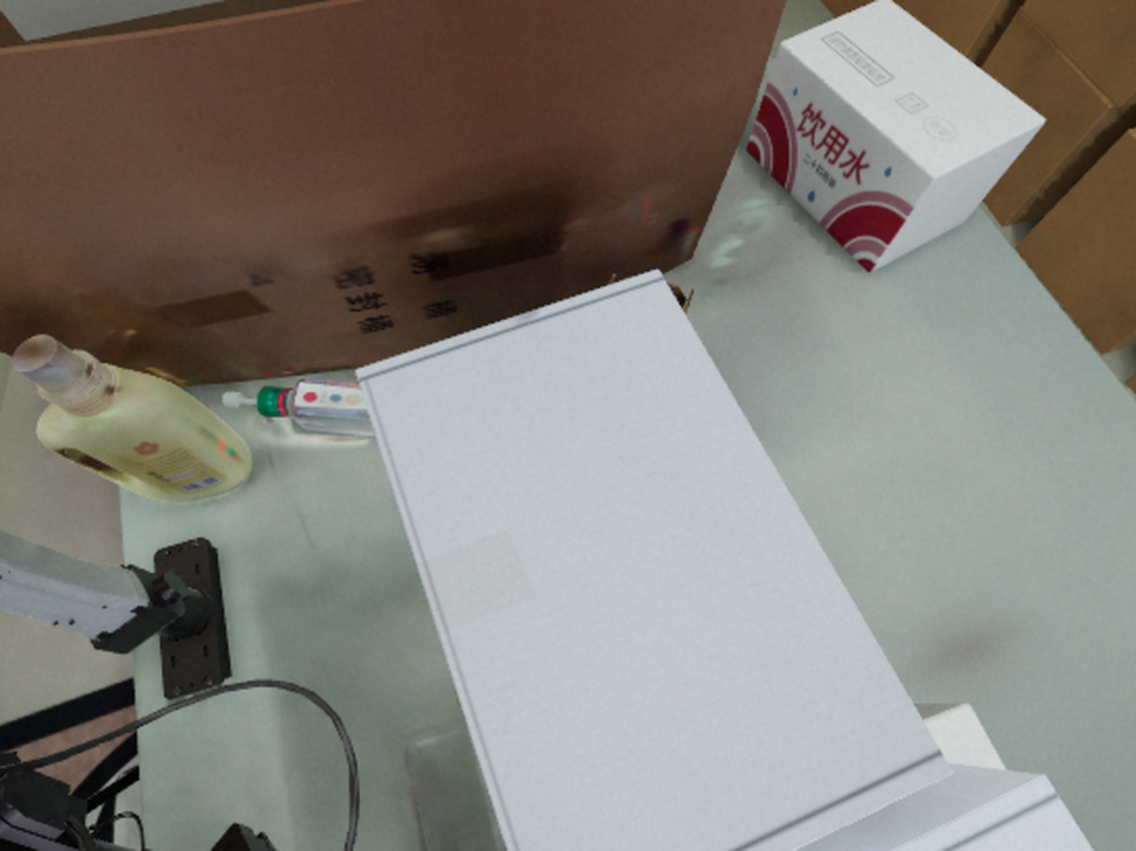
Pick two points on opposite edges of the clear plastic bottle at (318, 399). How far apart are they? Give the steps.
Real size ≈ 7.7 cm
Opposite edges: (315, 431), (320, 378)
Apparent size = √((320 - 315)² + (431 - 378)²) = 53 px
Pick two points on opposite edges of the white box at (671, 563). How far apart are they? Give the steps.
Real size ≈ 22.7 cm
Opposite edges: (450, 671), (795, 503)
Apparent size = √((795 - 450)² + (671 - 503)²) = 384 px
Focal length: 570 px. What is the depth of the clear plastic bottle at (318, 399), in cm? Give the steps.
Depth = focal length × real size / apparent size = 570 × 7.7 / 53 = 82.8 cm
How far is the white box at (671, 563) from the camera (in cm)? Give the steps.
Depth = focal length × real size / apparent size = 570 × 22.7 / 384 = 33.7 cm
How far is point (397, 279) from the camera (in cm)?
70.2
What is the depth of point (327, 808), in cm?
67.9
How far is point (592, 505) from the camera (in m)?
0.35
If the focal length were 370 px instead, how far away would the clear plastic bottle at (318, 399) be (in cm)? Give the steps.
Depth = focal length × real size / apparent size = 370 × 7.7 / 53 = 53.8 cm
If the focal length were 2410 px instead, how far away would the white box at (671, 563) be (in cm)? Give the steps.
Depth = focal length × real size / apparent size = 2410 × 22.7 / 384 = 142.5 cm
